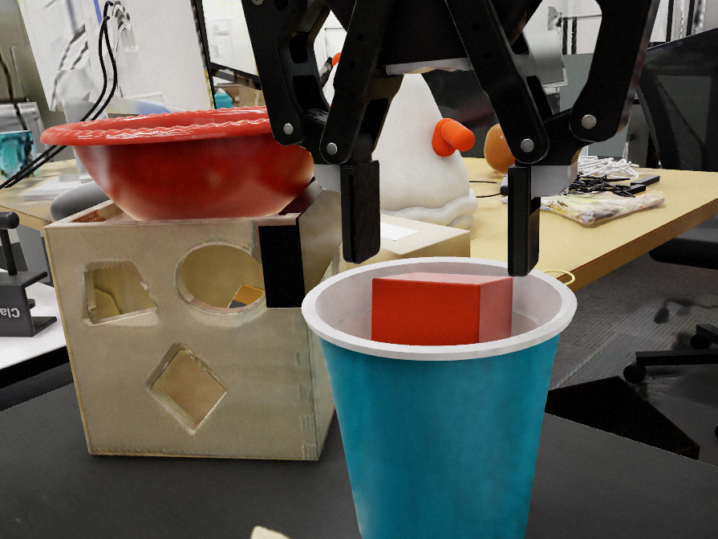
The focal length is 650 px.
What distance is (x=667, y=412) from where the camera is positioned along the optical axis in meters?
1.792

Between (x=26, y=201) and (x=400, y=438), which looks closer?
(x=400, y=438)

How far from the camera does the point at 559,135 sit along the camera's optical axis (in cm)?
20.4

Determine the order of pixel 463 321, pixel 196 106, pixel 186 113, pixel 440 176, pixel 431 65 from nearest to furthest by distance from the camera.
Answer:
pixel 431 65, pixel 463 321, pixel 186 113, pixel 440 176, pixel 196 106

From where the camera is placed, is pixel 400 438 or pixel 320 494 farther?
pixel 320 494

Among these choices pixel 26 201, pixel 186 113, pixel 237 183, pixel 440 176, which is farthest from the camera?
pixel 26 201

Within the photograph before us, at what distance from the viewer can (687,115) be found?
1674 mm

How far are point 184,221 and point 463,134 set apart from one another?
37.3 cm

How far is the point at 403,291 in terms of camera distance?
0.808 feet

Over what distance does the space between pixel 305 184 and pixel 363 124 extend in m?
0.122

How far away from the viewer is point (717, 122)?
166.1cm

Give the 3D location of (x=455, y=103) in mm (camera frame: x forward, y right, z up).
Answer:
(1746, 258, 447)

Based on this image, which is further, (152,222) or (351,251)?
(152,222)

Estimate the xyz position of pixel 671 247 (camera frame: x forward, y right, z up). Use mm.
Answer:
(1675, 799, 55)

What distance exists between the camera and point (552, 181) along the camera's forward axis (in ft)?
0.686

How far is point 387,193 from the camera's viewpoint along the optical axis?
2.171ft

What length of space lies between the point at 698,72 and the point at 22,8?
178.6cm

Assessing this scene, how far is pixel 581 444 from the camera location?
361 mm

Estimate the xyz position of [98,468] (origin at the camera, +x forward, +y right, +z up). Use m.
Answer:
(0.363, -0.148, -0.113)

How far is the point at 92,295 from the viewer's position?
13.74 inches

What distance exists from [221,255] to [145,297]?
0.210ft

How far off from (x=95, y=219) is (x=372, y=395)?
22.9 centimetres

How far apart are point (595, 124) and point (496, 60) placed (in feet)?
0.115
